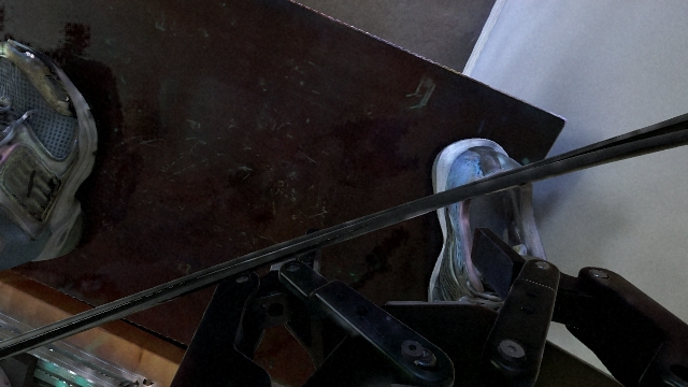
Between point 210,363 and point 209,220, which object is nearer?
point 210,363

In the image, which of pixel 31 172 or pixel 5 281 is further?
pixel 5 281

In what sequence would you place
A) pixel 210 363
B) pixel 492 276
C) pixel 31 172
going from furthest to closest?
1. pixel 31 172
2. pixel 492 276
3. pixel 210 363

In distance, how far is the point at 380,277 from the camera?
0.373 meters

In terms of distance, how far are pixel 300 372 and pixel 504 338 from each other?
421 millimetres

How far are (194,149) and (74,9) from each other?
0.205m

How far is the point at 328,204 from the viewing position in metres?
0.358

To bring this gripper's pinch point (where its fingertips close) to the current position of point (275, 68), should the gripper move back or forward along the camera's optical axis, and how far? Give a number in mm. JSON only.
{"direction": "forward", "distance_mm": 153}

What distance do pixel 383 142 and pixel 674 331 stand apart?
0.276 m

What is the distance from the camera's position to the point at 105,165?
14.70 inches

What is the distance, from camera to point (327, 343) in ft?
0.317

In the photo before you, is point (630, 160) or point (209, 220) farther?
point (209, 220)

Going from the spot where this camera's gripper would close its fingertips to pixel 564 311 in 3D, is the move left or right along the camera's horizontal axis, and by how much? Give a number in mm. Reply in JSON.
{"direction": "right", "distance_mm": 56}

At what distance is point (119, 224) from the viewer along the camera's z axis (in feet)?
1.282

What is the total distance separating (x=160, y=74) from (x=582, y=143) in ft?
1.697

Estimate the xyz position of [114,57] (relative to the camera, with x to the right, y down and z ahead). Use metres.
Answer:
(-0.274, -0.162, 0.342)

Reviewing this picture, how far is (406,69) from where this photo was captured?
31.6 centimetres

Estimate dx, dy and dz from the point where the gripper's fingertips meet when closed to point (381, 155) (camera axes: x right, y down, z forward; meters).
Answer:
(0.015, -0.072, 0.164)

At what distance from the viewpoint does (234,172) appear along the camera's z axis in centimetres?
36.0

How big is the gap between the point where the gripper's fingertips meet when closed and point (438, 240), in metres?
0.203

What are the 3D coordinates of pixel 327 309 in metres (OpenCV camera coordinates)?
(-0.005, 0.036, 0.089)

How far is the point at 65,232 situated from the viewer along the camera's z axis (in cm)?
37.2

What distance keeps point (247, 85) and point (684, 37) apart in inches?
17.62

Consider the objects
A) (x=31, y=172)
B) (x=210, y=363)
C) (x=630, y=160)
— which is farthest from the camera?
(x=31, y=172)

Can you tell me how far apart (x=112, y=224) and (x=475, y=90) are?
1.614 ft

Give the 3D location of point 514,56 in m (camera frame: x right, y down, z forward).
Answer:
(0.393, -0.316, 0.661)

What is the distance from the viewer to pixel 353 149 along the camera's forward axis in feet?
1.116
